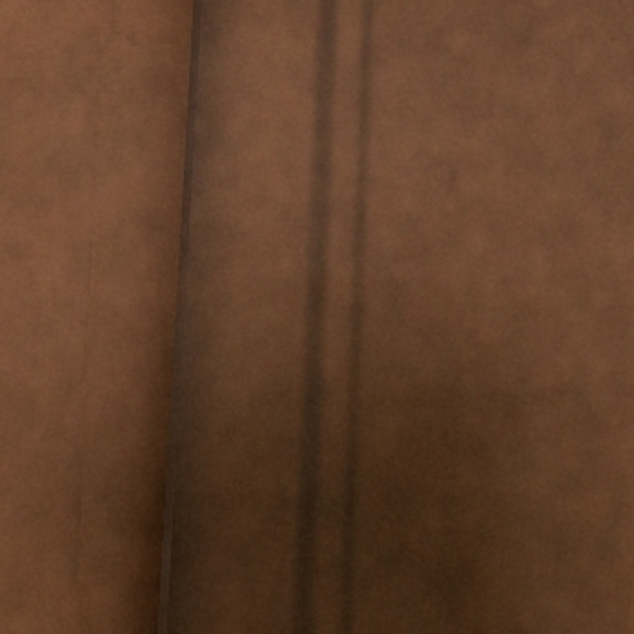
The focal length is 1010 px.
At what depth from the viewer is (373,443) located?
0.10m

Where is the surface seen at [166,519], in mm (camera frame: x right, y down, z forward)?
(-15, 21, 102)

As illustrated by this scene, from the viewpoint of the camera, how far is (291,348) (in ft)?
0.34

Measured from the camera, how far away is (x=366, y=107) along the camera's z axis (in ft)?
0.36

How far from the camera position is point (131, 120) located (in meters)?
0.11

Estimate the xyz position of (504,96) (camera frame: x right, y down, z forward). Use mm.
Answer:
(20, -23, 110)

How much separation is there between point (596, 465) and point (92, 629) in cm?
5.5

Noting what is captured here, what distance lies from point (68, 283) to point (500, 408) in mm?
48

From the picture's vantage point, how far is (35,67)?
0.376 ft

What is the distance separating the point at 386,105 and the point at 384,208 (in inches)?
0.44

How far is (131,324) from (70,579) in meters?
0.03

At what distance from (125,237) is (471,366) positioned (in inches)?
1.57

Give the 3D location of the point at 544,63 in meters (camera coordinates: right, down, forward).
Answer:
(0.024, -0.027, 0.110)

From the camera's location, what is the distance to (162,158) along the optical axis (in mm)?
113

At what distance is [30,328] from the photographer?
109mm

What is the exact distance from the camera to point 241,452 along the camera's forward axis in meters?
0.10

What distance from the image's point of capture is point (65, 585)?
0.340 feet
